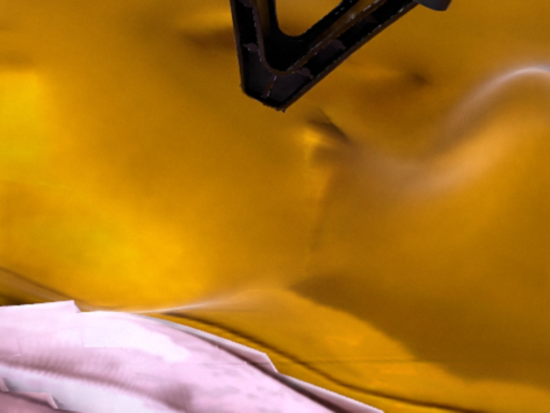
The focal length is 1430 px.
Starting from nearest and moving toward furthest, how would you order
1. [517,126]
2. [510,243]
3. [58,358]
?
1. [58,358]
2. [510,243]
3. [517,126]

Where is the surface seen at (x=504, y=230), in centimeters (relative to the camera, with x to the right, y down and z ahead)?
(6.4, 0.7, 40.0)

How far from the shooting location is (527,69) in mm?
474

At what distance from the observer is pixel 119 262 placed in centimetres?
42.2

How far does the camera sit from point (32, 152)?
0.435m

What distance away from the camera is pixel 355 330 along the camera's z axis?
0.383 metres

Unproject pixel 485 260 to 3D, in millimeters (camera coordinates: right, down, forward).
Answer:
(58, 15, 397)

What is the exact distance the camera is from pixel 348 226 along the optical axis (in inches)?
16.54

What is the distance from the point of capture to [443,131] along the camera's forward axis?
470 millimetres

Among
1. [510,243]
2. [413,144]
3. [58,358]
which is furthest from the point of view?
[413,144]

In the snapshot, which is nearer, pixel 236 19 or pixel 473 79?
pixel 236 19

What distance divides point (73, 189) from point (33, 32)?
0.207 feet

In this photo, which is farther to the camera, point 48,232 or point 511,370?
point 48,232

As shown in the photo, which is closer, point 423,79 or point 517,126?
point 517,126

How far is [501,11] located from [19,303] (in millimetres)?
222

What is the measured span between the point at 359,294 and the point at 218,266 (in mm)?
47

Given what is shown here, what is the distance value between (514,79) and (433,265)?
0.088 m

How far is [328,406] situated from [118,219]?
0.112 meters

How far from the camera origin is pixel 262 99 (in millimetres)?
383

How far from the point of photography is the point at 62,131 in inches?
17.37

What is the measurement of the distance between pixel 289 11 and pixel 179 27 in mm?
42

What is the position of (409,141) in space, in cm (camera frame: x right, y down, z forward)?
(4.5, -2.2, 47.5)

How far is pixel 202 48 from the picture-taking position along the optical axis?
1.566ft
